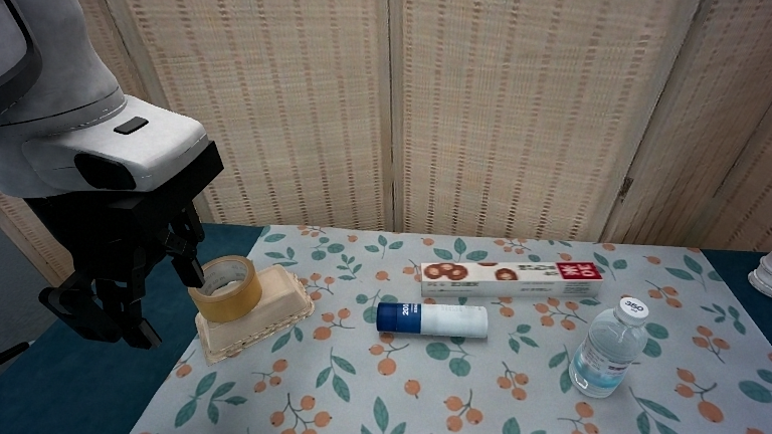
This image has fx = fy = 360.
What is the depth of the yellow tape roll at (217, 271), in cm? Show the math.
True span: about 10.7 cm
Opposite edges: (212, 260), (240, 317)
Apparent span = sqrt((240 - 212)^2 + (317 - 260)^2) = 64 px
Depth = focal length * true span / apparent span = 360 * 10.7 / 64 = 60.2 cm
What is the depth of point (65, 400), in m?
0.515
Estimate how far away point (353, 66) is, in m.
0.765
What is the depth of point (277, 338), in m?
0.584
